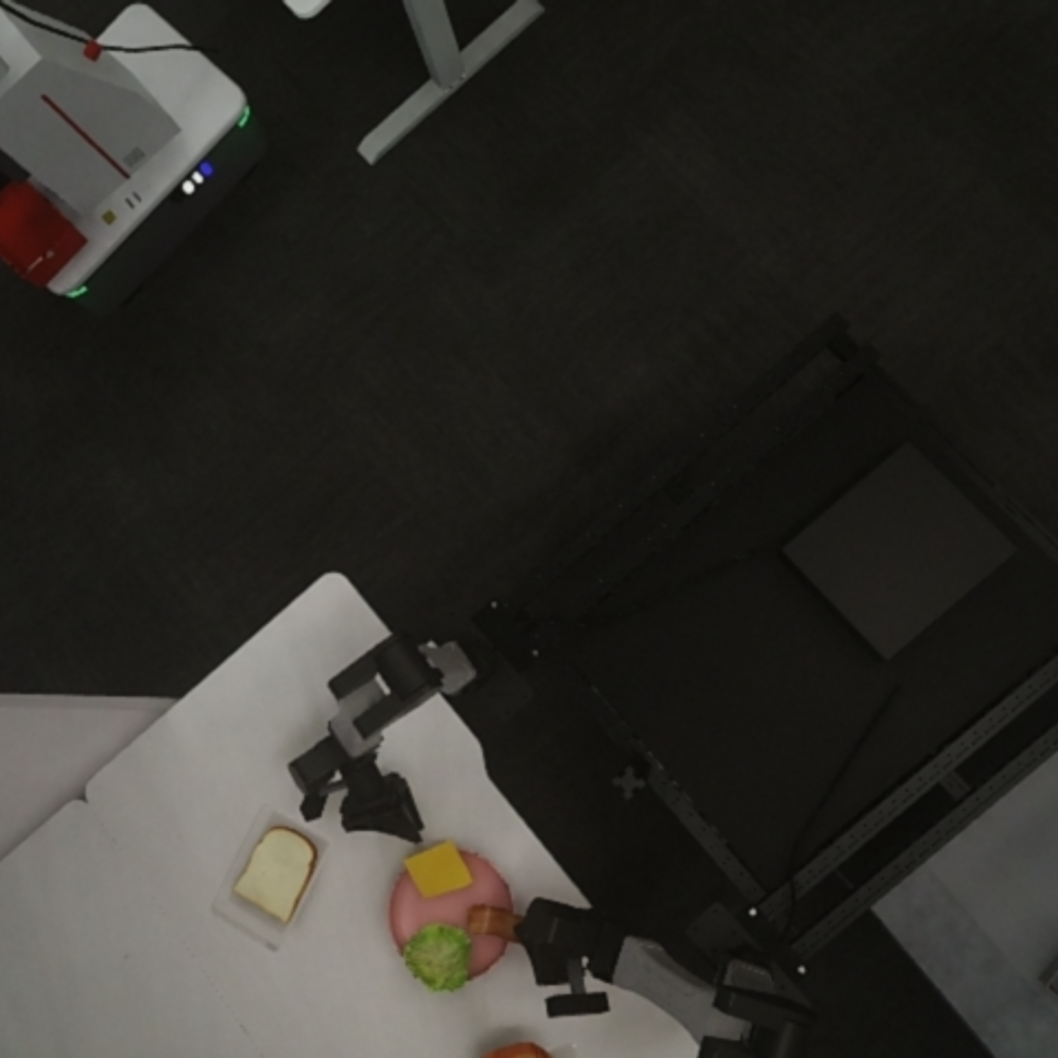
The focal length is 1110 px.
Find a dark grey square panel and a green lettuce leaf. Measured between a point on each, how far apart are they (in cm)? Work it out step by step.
Dark grey square panel: at (907, 567), depth ~ 168.6 cm
Green lettuce leaf: at (437, 951), depth ~ 178.4 cm
Difference in the image plane ~ 94.3 cm
Depth difference = 178.4 - 168.6 = 9.8 cm
Straight-line distance = sqrt(difference in the image plane**2 + depth difference**2) = sqrt(94.3**2 + 9.8**2) = 94.8 cm
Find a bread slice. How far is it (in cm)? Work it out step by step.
Position in the image: (285, 851)
Edge pixels: (260, 906), (300, 833)
Size in the image = sqrt((300 - 260)**2 + (906 - 833)**2) = 83 px
Actual size ~ 13.5 cm
Distance = focal length * actual size / size in the image = 1110 * 13.5 / 83 = 180.5 cm
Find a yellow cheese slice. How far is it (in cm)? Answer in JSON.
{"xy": [428, 867], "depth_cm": 178.7}
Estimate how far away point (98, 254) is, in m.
2.67
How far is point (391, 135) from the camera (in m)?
2.84
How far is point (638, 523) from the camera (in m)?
2.59
